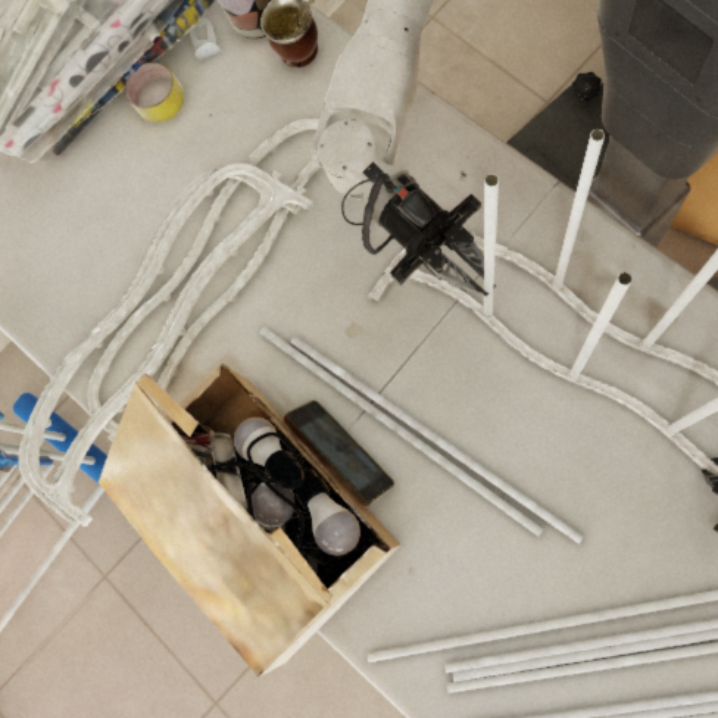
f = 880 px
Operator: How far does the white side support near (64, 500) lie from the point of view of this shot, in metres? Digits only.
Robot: 1.27
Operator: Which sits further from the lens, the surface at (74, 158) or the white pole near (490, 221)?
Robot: surface at (74, 158)
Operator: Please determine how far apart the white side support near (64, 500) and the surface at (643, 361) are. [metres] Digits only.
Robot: 0.85
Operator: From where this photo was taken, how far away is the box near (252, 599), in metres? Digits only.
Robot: 1.03
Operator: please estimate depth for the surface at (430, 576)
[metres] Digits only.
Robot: 1.22
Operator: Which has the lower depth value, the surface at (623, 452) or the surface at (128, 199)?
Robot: surface at (623, 452)
